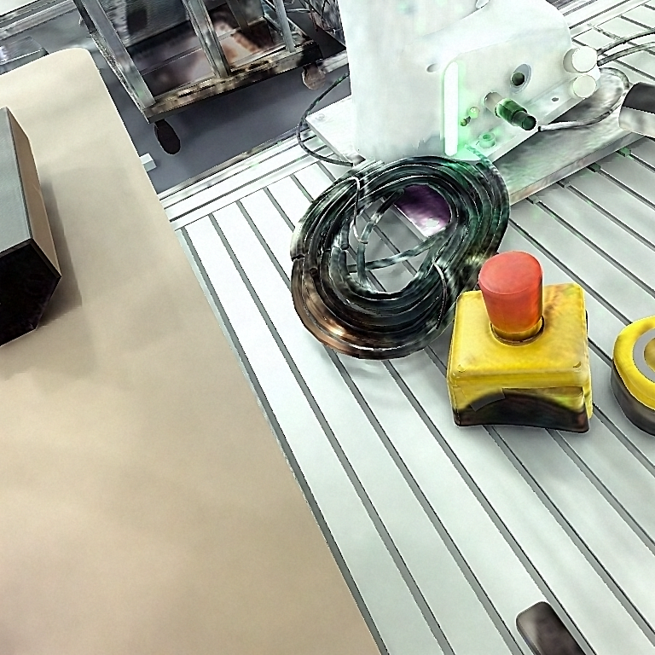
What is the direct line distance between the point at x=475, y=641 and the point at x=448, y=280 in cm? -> 22.9 centimeters
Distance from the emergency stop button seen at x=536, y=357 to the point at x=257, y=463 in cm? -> 18.5 centimeters
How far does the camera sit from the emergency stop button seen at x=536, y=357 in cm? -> 36.8 centimeters
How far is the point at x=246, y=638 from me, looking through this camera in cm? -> 22.0 centimeters
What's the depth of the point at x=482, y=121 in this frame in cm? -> 53.1 centimeters
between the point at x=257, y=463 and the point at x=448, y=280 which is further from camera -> The point at x=448, y=280
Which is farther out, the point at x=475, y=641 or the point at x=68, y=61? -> The point at x=68, y=61
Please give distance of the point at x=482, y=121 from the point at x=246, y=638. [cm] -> 44.5 centimeters
